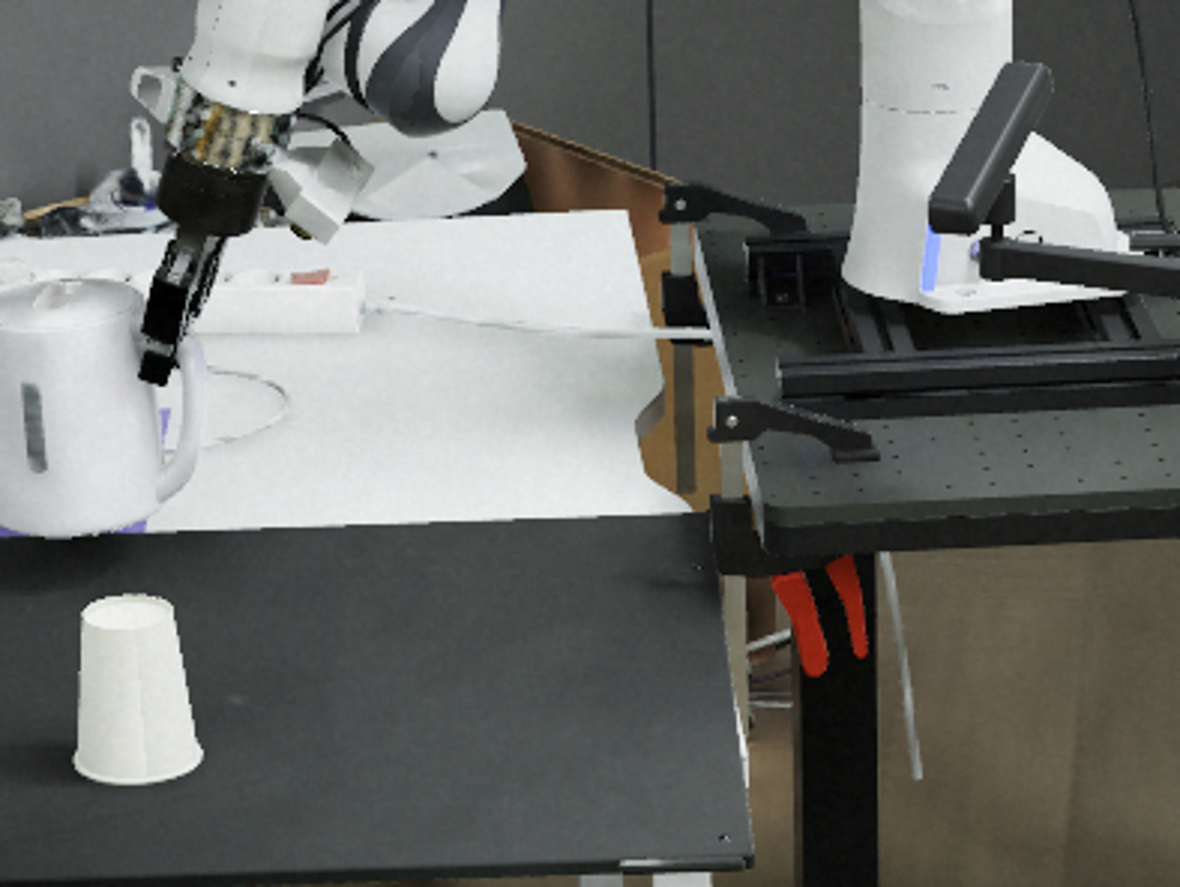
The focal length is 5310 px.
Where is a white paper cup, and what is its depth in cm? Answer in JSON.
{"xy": [130, 750], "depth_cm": 350.5}
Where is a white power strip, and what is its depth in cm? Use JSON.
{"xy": [253, 313], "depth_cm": 437.7}
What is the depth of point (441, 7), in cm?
367.6
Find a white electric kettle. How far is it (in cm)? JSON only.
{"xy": [64, 453], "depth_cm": 379.4}
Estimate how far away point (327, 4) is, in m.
3.700
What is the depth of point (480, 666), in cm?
367.3
